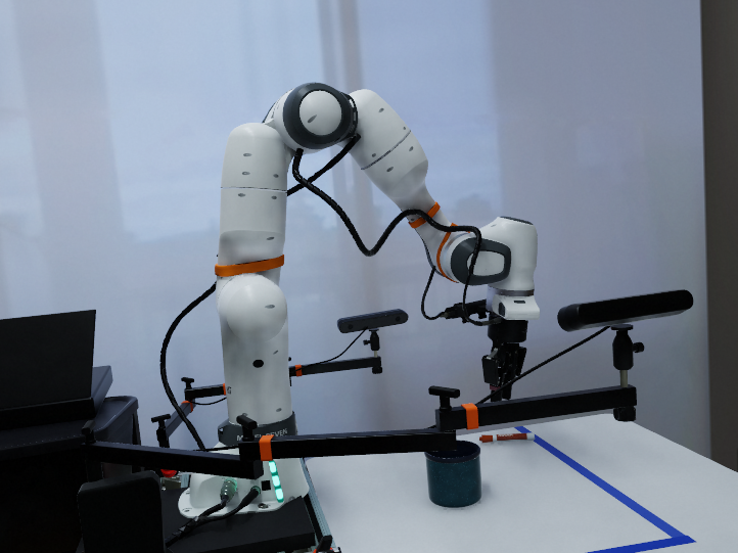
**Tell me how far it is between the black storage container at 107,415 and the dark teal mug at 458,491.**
62 centimeters

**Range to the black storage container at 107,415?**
123 centimeters

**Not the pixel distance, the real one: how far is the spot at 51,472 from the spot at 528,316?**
83 centimeters

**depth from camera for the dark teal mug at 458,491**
125 centimeters

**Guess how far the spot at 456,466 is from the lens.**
124 centimeters

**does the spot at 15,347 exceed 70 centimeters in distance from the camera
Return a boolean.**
true

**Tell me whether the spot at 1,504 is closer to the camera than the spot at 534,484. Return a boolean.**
true

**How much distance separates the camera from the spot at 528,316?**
130 centimeters

